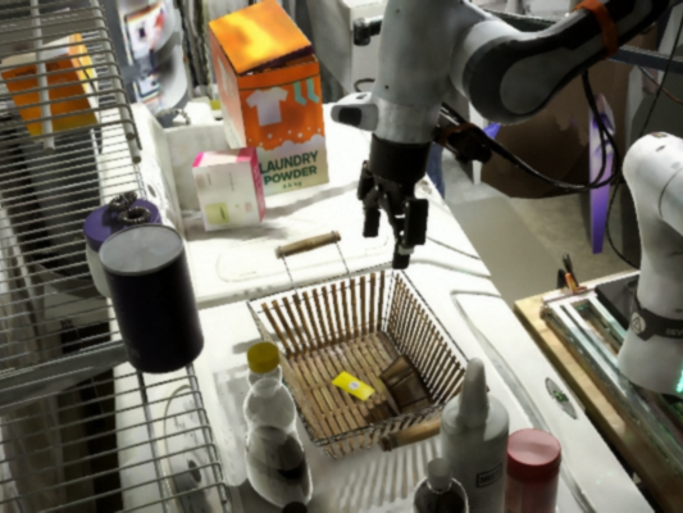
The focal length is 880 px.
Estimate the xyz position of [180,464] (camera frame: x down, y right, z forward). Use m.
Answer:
(0.253, -0.196, 1.078)

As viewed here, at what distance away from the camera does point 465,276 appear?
5.343ft

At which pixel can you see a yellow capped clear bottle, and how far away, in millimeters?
[282, 452], 1109 millimeters

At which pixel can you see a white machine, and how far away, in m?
[600, 486], 1.208 m

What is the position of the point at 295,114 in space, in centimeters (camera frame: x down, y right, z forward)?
(-27.5, -8.9, 171.4)

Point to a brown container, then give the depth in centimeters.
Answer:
(401,387), 124.6 centimeters

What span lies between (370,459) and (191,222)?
2.298 ft

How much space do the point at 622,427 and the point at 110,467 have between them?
152.6 centimetres

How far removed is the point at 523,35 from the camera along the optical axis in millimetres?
962

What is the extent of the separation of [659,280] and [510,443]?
0.406 metres

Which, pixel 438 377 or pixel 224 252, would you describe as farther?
pixel 224 252

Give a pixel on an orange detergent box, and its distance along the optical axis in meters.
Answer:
[274,77], 1.659 meters

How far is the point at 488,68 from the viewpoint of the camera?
3.118 ft

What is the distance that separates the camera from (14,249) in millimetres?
2321

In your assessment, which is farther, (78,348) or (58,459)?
(78,348)

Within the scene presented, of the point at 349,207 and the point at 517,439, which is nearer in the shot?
the point at 517,439

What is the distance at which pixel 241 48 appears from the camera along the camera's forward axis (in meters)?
1.713

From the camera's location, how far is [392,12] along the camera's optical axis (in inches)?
39.34

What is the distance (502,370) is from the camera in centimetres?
143.3

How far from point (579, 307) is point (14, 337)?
1209 millimetres

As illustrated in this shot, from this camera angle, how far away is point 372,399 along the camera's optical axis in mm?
1318

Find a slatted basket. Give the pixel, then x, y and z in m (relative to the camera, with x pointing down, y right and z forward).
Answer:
(296, 389), at (0.196, -0.066, 1.305)

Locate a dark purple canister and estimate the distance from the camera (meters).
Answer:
[132,272], 0.863 meters
